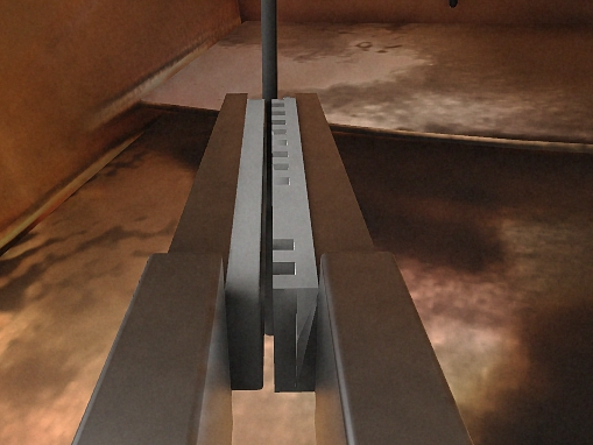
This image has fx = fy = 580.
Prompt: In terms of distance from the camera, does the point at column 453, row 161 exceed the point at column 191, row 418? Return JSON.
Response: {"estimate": true}

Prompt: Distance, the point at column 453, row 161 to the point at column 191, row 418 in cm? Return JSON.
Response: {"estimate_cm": 17.8}

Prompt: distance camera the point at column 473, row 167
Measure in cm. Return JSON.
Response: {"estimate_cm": 19.2}

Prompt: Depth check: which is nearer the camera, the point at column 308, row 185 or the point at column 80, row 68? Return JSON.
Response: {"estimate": "point at column 308, row 185"}

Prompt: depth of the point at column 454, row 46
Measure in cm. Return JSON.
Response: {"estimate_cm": 26.1}

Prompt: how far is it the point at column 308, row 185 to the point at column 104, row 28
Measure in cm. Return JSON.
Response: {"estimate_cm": 18.1}

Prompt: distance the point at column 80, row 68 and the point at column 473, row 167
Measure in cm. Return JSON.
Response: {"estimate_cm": 14.1}

